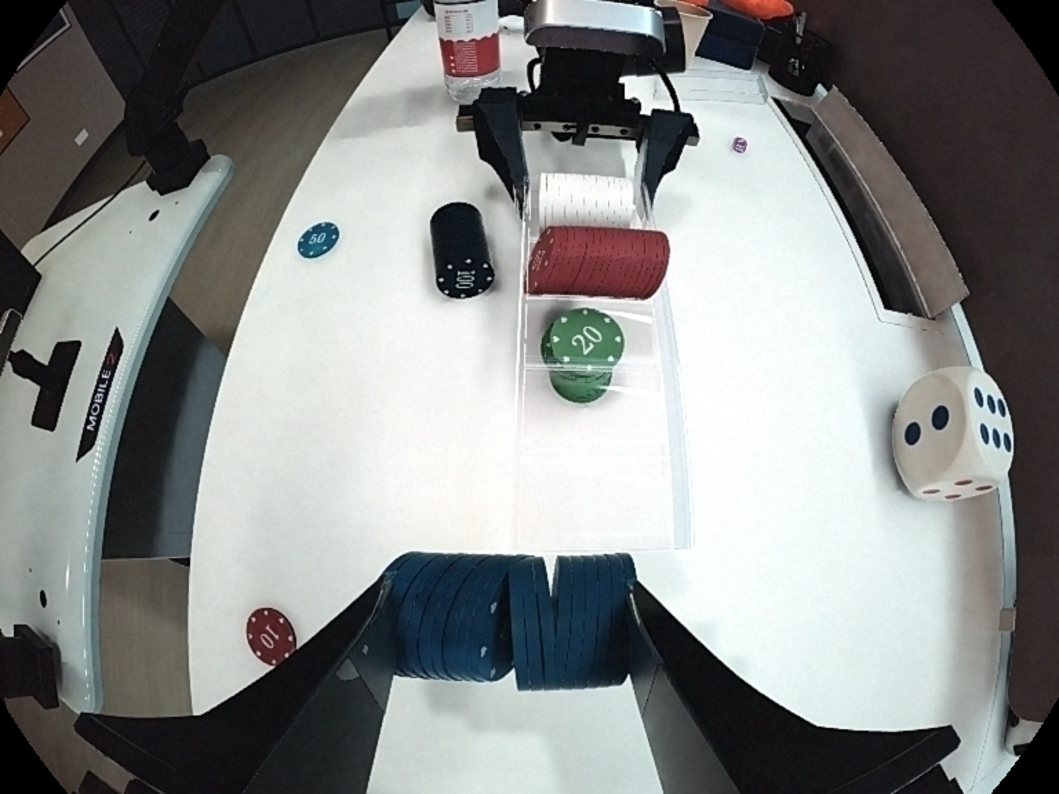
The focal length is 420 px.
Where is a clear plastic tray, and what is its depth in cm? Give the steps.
Position in the image: (612, 492)
Opposite edges: (515, 363), (680, 369)
Size in the image = sqrt((680 - 515)^2 + (369 - 363)^2) = 165 px
Real size ≈ 7.3 cm
Distance from the camera = focal length * real size / size in the image = 420 * 7.3 / 165 = 18.6 cm
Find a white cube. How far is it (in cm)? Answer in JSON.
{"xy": [936, 416], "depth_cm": 19.3}
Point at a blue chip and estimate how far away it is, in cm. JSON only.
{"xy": [321, 241], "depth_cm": 30.1}
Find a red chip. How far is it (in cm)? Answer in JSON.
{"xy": [277, 637], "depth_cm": 19.6}
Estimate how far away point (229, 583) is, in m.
0.209
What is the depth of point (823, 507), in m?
0.227
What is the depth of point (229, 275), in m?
1.228
